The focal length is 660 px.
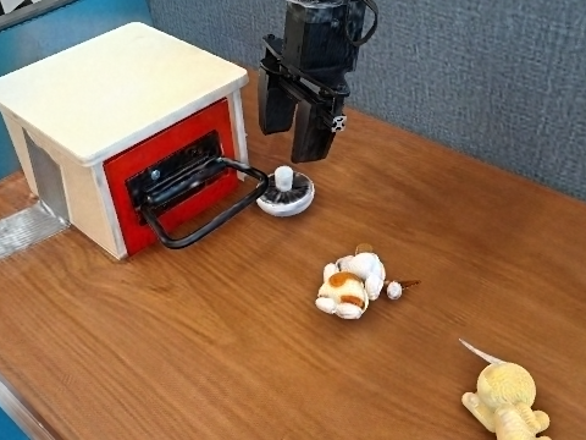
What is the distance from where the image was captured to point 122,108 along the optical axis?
1.580ft

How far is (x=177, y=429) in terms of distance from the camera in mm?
396

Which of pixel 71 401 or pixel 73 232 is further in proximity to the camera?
pixel 73 232

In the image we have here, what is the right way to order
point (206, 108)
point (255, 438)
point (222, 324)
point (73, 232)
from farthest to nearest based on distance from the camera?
point (73, 232)
point (206, 108)
point (222, 324)
point (255, 438)

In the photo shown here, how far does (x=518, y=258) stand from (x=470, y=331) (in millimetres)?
83

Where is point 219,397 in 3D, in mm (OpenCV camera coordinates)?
(-46, 110, 411)

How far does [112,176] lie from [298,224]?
149mm

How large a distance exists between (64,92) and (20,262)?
0.135m

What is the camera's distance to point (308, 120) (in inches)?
17.03

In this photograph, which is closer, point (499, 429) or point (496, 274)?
point (499, 429)

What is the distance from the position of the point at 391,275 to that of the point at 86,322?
0.219 meters

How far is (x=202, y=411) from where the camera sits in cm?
40.4

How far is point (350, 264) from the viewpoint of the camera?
1.512 feet

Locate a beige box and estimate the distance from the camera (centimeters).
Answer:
(101, 116), 47.4 centimeters

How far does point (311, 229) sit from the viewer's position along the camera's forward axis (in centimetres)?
52.4

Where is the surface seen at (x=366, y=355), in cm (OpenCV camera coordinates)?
(4.8, 8.8, 42.9)

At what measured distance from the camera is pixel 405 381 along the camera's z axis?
41.1 cm

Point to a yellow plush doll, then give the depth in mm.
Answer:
[517, 391], 370 mm

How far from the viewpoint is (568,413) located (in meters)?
0.388

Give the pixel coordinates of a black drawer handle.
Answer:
[143, 194]
